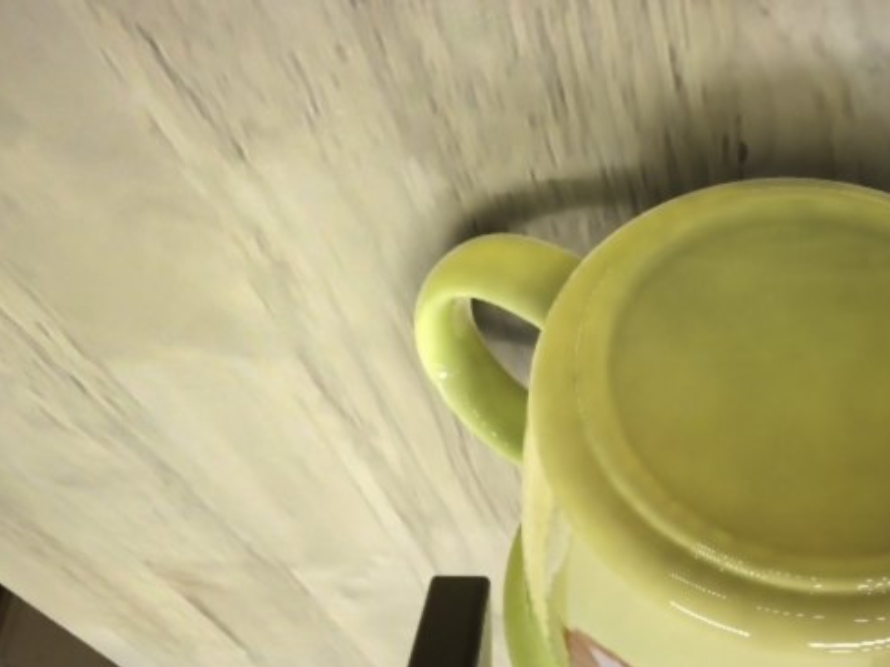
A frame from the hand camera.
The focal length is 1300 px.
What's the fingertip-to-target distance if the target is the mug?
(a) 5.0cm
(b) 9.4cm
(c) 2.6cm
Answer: c
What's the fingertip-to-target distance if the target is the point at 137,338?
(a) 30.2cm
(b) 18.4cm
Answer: b
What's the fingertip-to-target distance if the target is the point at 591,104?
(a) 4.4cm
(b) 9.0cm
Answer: b
